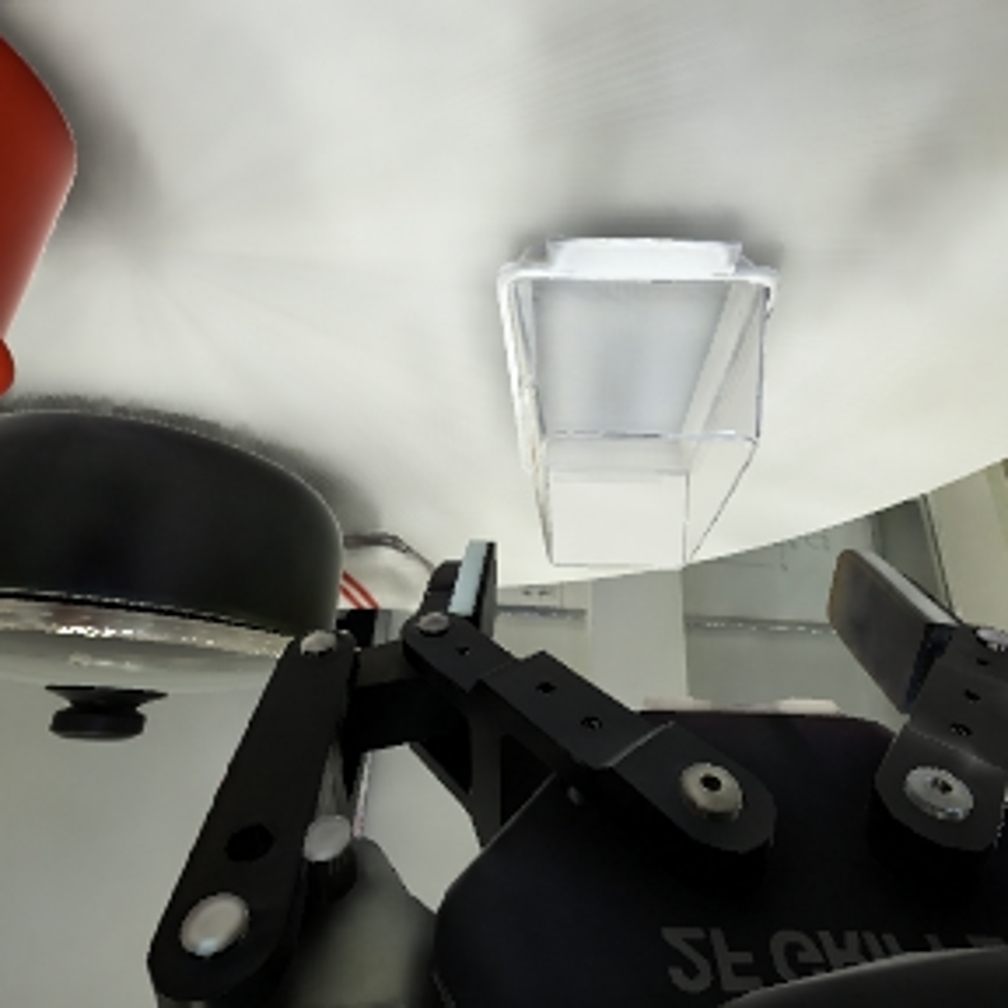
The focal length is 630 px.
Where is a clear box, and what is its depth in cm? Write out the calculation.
Pixel: (666, 404)
Edge pixels: (525, 421), (762, 426)
Apparent span = √((762 − 525)² + (426 − 421)²) = 237 px
Physical span ≈ 8.3 cm
Depth = focal length × physical span ÷ apparent span = 630 × 8.3 ÷ 237 = 22.1 cm
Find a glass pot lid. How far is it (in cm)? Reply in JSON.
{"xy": [117, 656], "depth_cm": 30.2}
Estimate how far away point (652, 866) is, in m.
0.069
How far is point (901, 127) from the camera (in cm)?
18.7
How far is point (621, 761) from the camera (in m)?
0.072
